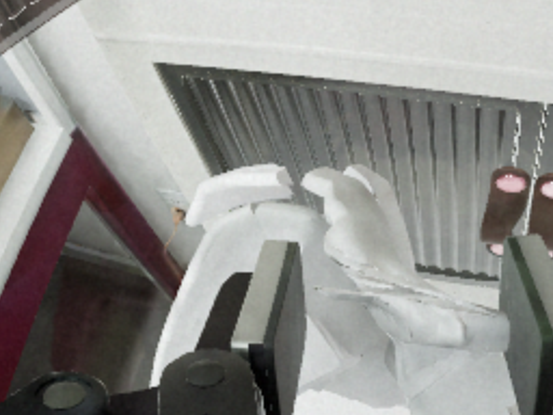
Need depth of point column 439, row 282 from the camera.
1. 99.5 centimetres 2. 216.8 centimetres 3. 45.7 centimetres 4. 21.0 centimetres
3
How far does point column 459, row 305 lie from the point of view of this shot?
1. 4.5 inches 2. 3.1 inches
1
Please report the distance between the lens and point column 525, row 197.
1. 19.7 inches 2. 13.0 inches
2
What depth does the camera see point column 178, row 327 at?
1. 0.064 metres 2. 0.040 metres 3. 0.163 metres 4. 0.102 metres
3
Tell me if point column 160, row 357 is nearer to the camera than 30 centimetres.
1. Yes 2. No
1
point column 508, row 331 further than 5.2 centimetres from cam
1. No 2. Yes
2
